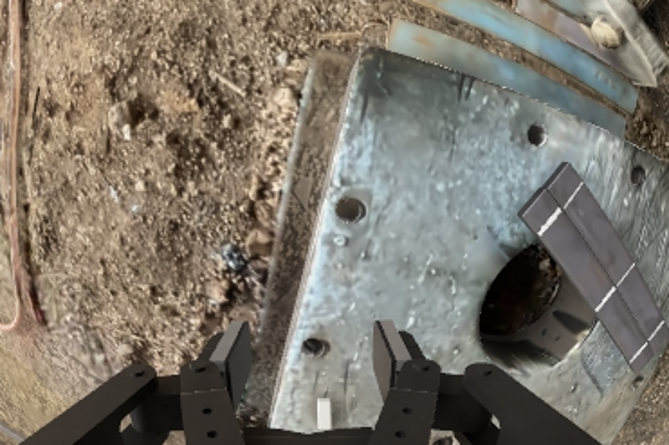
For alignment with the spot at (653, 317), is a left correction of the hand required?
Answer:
no
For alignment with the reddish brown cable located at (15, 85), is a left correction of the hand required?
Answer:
yes
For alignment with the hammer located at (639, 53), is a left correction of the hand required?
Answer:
no
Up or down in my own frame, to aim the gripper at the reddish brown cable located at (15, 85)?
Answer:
up
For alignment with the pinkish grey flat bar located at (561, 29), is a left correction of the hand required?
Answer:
no
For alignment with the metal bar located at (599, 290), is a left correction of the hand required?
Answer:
no
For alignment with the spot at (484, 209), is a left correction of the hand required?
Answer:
no
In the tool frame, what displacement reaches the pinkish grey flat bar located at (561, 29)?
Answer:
21.0 cm right; 19.5 cm up; 13.5 cm forward
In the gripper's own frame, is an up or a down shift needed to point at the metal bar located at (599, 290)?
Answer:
down
